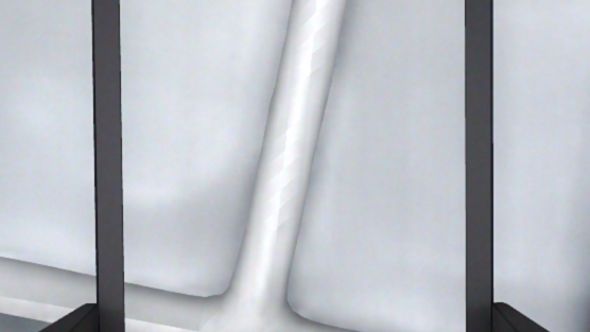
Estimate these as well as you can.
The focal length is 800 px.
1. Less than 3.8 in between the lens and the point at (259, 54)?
no
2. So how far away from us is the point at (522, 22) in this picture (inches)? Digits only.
8.2
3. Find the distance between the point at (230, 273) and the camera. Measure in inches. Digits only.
8.2
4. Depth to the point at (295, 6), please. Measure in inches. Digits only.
8.0
